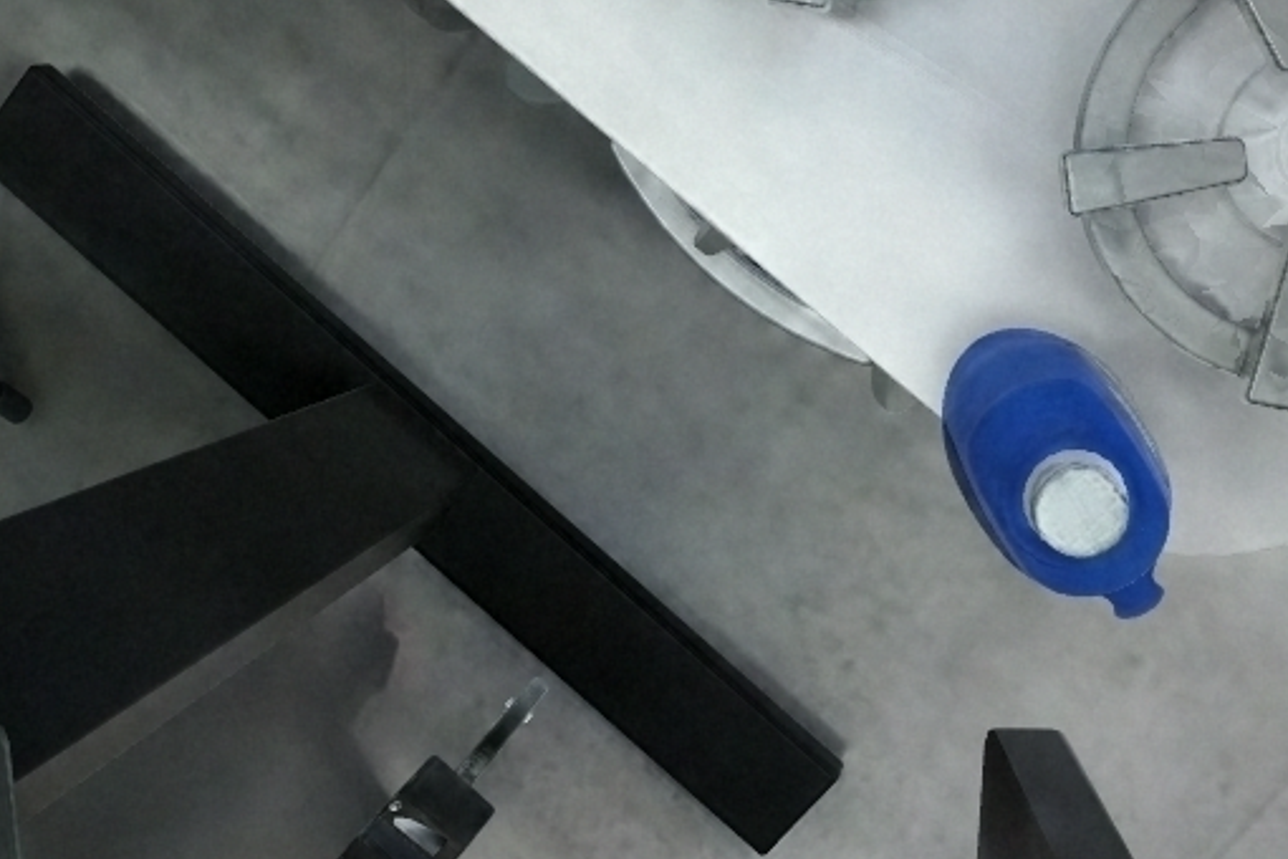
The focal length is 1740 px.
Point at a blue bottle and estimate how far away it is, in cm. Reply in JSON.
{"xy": [1064, 390], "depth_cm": 41.3}
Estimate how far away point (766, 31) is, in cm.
50.3
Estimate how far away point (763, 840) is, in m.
0.969
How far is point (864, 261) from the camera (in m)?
0.508
